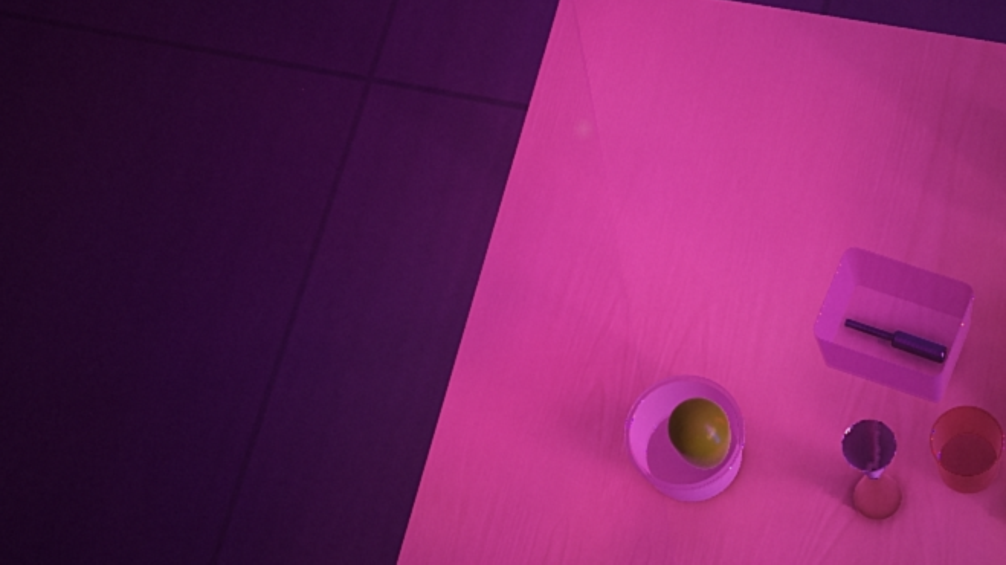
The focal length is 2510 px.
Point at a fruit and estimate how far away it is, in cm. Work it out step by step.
Location: (695, 434)
Edges: (673, 446), (727, 419)
Size in the image = √((727 - 673)² + (446 - 419)²) = 60 px
Real size ≈ 5.7 cm
Depth = focal length · real size / size in the image = 2510 · 5.7 / 60 = 238.4 cm
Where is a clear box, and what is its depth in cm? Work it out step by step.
Location: (919, 309)
Edges: (824, 300), (961, 346)
Size in the image = √((961 - 824)² + (346 - 300)²) = 145 px
Real size ≈ 13.5 cm
Depth = focal length · real size / size in the image = 2510 · 13.5 / 145 = 233.7 cm
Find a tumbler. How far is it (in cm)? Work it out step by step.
Location: (973, 454)
Edges: (967, 406), (967, 493)
Size in the image = 493 - 406 = 87 px
Real size ≈ 8.5 cm
Depth = focal length · real size / size in the image = 2510 · 8.5 / 87 = 245.2 cm
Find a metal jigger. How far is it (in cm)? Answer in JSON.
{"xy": [877, 503], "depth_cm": 233.4}
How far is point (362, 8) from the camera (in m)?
3.544
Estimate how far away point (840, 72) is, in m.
2.546
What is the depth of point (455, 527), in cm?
242.2
